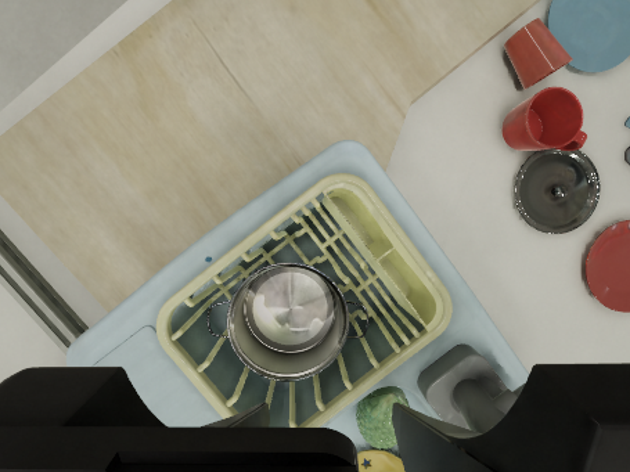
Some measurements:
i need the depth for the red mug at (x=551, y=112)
approx. 11 in
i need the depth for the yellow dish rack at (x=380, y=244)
approx. 9 in
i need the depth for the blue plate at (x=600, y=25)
approx. 11 in
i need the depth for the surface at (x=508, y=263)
approx. 12 in
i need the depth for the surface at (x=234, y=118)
approx. 11 in
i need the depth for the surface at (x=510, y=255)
approx. 12 in
